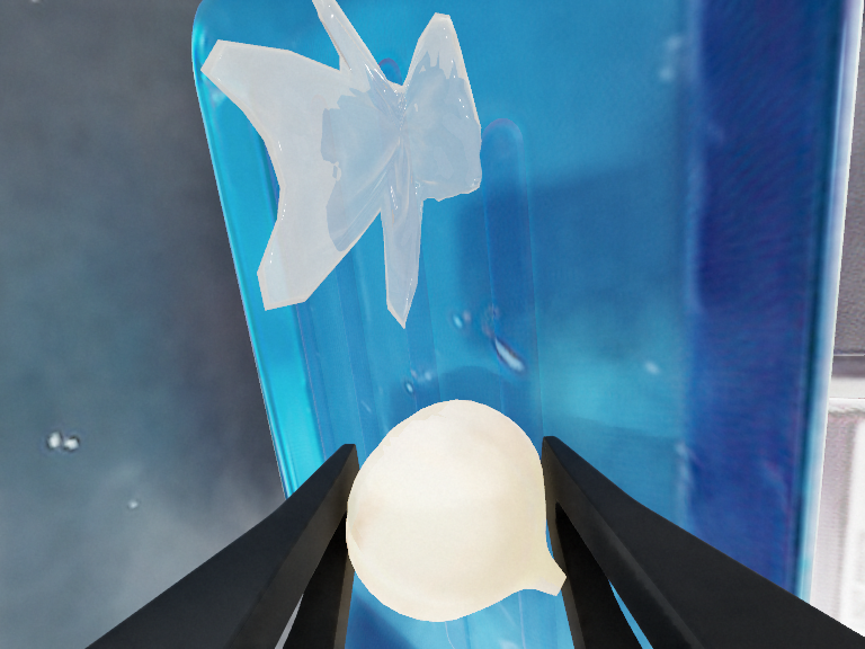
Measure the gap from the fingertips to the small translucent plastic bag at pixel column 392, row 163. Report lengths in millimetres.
93
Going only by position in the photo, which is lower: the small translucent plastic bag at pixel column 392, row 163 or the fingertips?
the fingertips
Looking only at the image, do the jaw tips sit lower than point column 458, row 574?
no
